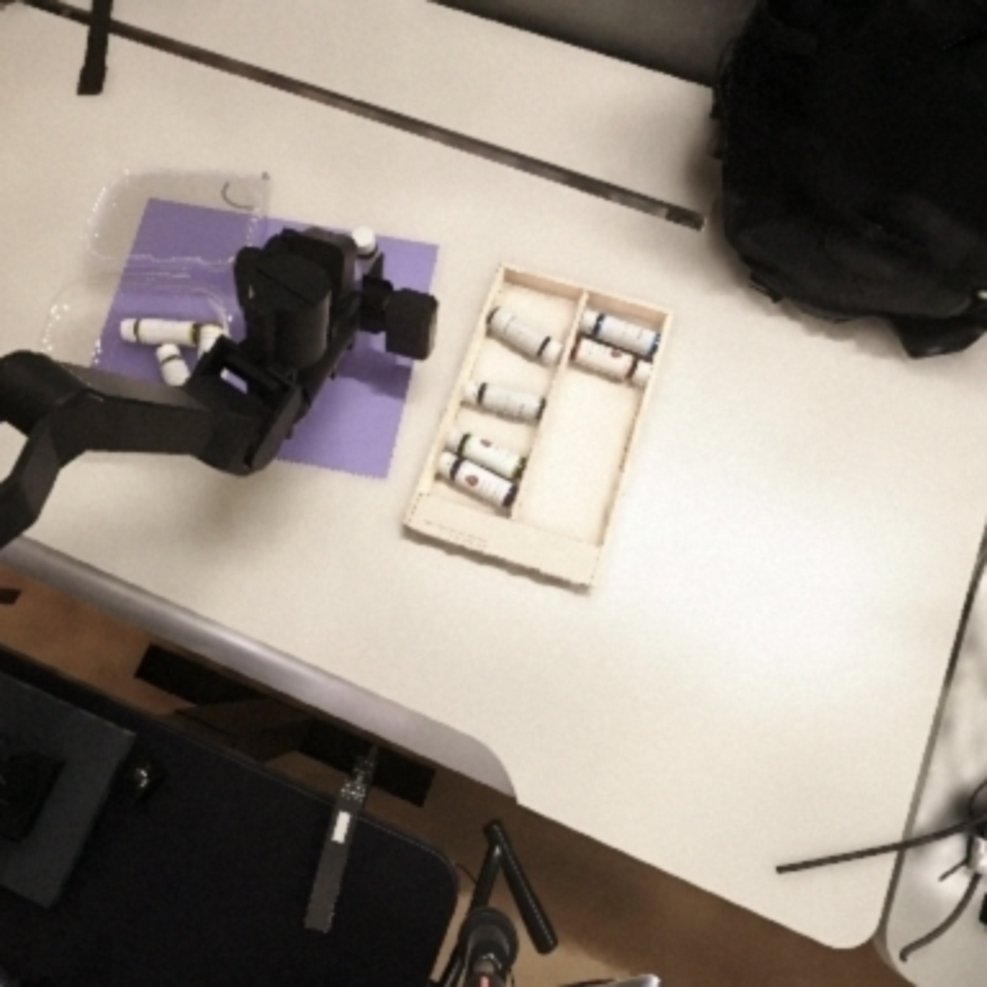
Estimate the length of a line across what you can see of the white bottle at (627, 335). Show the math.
Real span ≈ 6.5 cm
Opposite edges: (594, 323), (657, 346)
Apparent span = √((657 − 594)² + (346 − 323)²) = 67 px
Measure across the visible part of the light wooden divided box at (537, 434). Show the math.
Real span ≈ 28.5 cm
Opposite edges: (498, 558), (586, 285)
Apparent span = √((586 − 498)² + (558 − 285)²) = 287 px
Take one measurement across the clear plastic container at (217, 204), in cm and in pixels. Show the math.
Real span ≈ 18.0 cm
Opposite edges: (89, 213), (264, 222)
Apparent span = √((264 − 89)² + (222 − 213)²) = 175 px
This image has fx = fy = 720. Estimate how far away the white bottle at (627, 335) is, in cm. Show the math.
Distance = focal length × real span / apparent span = 720 × 6.5 / 67 = 69.9 cm
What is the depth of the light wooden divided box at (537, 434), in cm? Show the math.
Distance = focal length × real span / apparent span = 720 × 28.5 / 287 = 71.5 cm
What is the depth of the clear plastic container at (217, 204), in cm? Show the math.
Distance = focal length × real span / apparent span = 720 × 18.0 / 175 = 74.1 cm
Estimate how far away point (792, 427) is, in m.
0.70
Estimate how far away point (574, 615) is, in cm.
66.6
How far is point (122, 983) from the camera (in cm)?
57.5
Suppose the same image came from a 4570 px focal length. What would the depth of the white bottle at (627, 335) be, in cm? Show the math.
Distance = focal length × real span / apparent span = 4570 × 6.5 / 67 = 443.4 cm
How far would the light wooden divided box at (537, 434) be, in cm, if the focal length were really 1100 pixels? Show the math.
Distance = focal length × real span / apparent span = 1100 × 28.5 / 287 = 109.2 cm
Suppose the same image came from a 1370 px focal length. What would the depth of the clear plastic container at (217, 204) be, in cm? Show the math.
Distance = focal length × real span / apparent span = 1370 × 18.0 / 175 = 140.9 cm
